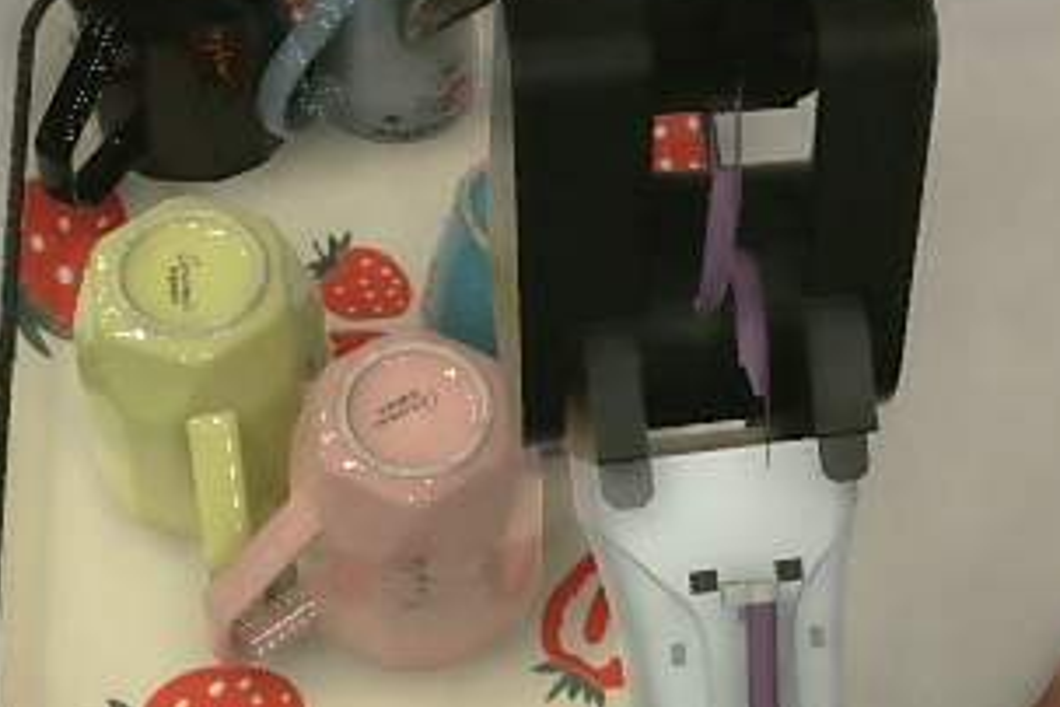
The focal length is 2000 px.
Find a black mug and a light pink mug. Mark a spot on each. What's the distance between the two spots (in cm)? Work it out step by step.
Black mug: at (159, 8), depth: about 69.4 cm
Light pink mug: at (390, 467), depth: about 59.7 cm
Offset in the image plane: about 18.2 cm
Depth offset = 69.4 - 59.7 = 9.7 cm
Straight-line distance = sqrt(offset in the image plane^2 + depth offset^2) = sqrt(18.2^2 + 9.7^2) = 20.6 cm
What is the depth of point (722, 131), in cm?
82.8
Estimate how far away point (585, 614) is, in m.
0.703
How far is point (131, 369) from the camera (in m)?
0.616
